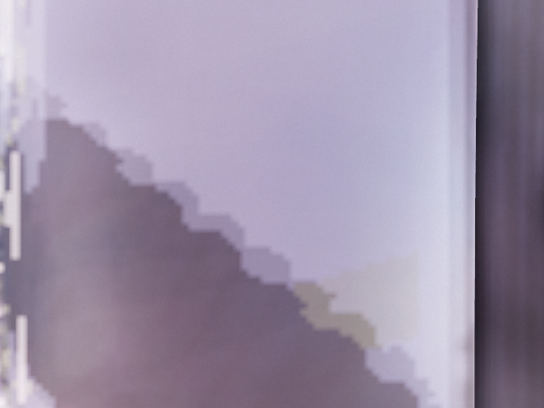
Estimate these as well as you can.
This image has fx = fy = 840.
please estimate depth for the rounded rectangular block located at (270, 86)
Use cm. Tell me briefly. The camera is 9.0cm from the rounded rectangular block located at (270, 86).
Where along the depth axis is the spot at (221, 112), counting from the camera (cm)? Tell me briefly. Somewhere near 8.9cm.
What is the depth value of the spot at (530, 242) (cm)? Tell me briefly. 10.4cm, roughly.
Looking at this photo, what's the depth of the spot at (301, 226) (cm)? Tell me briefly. Somewhere near 9.0cm.
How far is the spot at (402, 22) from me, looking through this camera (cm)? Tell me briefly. It's 9.0cm away.
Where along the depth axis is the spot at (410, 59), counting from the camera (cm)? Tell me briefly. Maybe 9.1cm.
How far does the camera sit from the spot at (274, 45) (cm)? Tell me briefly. The depth is 8.9cm.
